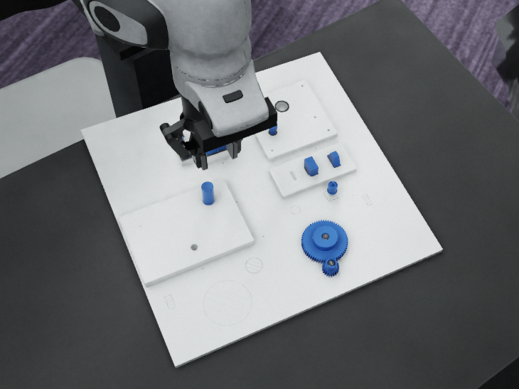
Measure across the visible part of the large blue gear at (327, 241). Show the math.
Physical span ~ 6.3 cm
Opposite edges: (301, 241), (348, 241)
Apparent span = 348 - 301 = 47 px
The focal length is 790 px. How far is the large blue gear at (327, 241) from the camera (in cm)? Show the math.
Distance = focal length * physical span / apparent span = 790 * 6.3 / 47 = 105.9 cm
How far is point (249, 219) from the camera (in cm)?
107.6
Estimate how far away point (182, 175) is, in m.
1.105
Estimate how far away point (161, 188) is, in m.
1.090
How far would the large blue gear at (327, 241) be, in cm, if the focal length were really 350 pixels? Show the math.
Distance = focal length * physical span / apparent span = 350 * 6.3 / 47 = 46.9 cm
